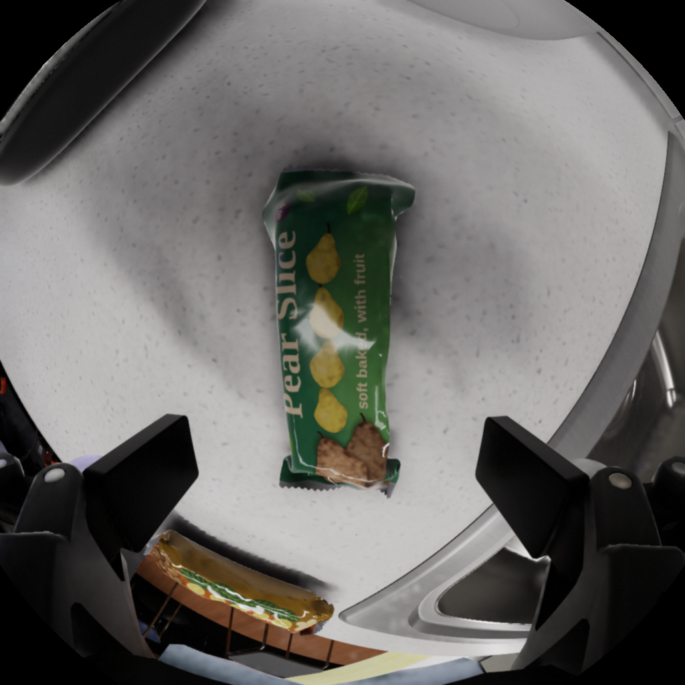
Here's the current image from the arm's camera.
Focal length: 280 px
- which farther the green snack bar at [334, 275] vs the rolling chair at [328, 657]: rolling chair
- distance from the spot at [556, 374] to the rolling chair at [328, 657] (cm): 188.6
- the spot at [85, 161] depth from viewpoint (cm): 9.4
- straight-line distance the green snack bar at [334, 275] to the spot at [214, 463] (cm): 10.5
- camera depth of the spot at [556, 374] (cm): 11.0
